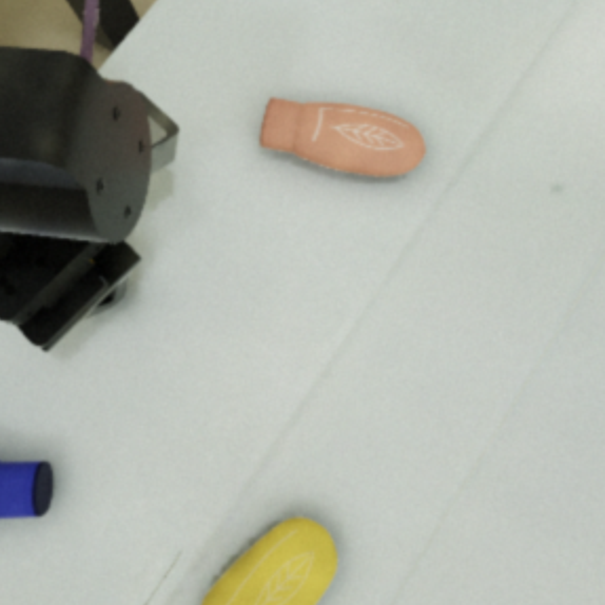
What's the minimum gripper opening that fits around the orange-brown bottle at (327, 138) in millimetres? approx. 43 millimeters
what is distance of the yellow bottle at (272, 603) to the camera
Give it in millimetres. approx. 319 millimeters
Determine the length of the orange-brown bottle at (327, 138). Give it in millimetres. approx. 103 millimeters
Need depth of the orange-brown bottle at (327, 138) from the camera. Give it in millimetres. approx. 385 millimeters
